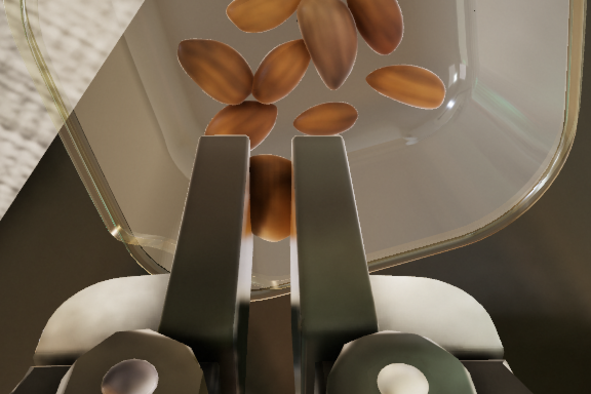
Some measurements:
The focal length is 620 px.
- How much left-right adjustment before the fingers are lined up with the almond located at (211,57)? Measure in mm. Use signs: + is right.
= -13
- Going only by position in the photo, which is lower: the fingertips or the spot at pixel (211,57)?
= the fingertips
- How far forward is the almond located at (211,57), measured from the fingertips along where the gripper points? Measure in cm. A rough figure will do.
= 4
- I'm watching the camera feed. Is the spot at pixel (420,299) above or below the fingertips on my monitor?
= below
